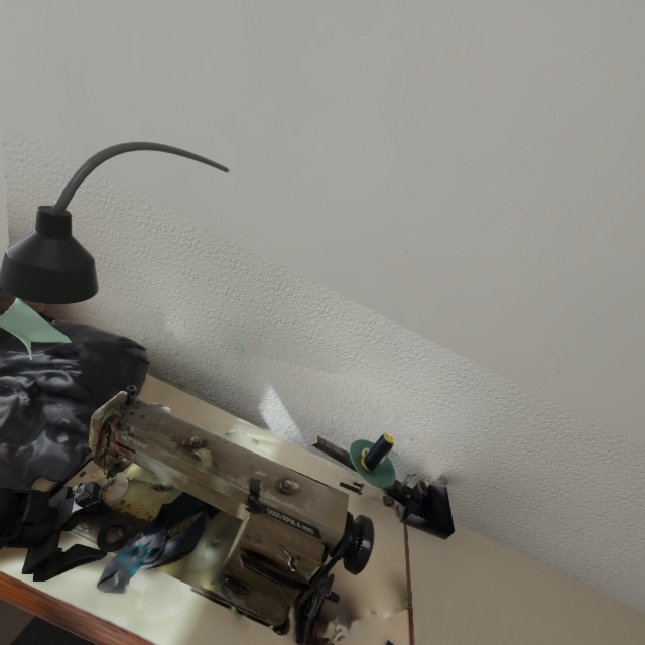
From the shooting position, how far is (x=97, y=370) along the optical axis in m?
0.724

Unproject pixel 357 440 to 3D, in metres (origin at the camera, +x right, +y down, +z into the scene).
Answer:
(0.098, 0.333, 0.876)

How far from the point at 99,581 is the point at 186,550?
13.2 centimetres

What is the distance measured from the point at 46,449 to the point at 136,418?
0.264m

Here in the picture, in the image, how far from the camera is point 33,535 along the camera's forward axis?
0.458 m

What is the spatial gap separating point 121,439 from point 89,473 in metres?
0.213

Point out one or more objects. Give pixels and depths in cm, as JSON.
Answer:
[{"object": "dark fabric strip", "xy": [150, 550], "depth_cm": 56.5}, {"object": "black ring", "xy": [122, 523], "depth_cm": 58.1}, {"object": "black sewing machine handwheel", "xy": [359, 549], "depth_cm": 52.0}, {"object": "black thread cone", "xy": [381, 453], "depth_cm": 79.1}, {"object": "green spool disc", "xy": [386, 474], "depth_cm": 83.4}, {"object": "dark metal bracket", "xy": [331, 449], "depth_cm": 85.6}]

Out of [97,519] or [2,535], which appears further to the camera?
[97,519]

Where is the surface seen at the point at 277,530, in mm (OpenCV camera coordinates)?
(-75, 346, 518)

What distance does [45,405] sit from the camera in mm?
643

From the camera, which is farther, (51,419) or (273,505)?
(51,419)

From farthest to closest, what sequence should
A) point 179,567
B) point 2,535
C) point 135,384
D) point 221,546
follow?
point 135,384, point 221,546, point 179,567, point 2,535

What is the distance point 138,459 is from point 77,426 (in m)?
0.241

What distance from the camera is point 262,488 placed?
51.5cm

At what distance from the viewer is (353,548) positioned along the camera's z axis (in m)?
0.530

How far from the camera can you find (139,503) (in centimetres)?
62.6

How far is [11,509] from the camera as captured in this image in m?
0.451

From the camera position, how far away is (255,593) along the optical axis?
58.1 centimetres
